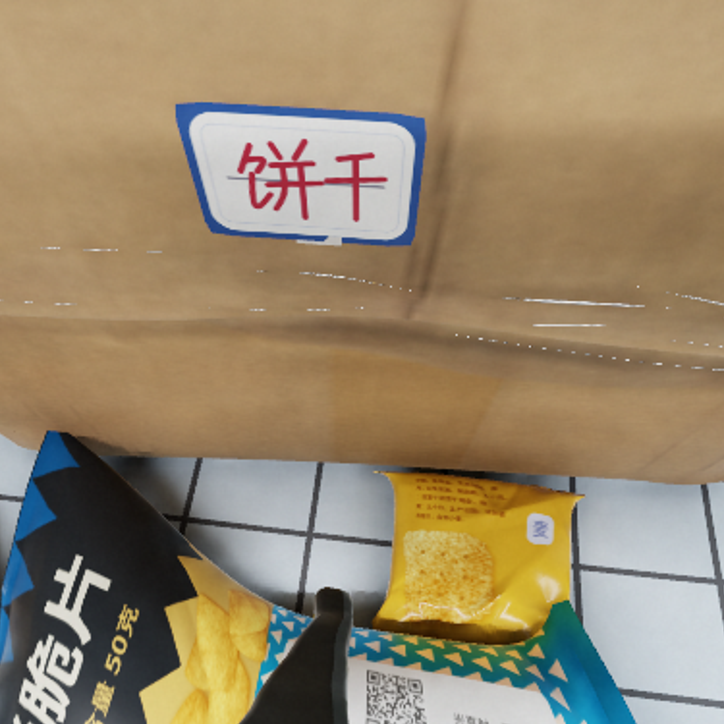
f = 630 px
does the spot at 371,157 exceed 6 cm in distance from the camera Answer: Yep
am i right that the spot at 452,194 is further from camera than the spot at 377,495 Answer: Nope
How far apart, point to point, are the spot at 634,224 and the spot at 371,157 in cm? Answer: About 4.8 cm
how much deeper in the frame is the spot at 64,699 than the spot at 634,224
I need it in cm. Answer: About 4.0 cm
How far away from the viewer does the spot at 68,472 sit in cm? Answer: About 20.1 cm
How far does the spot at 325,574 lie from the point of view of this shot in cm? Answer: About 22.1 cm
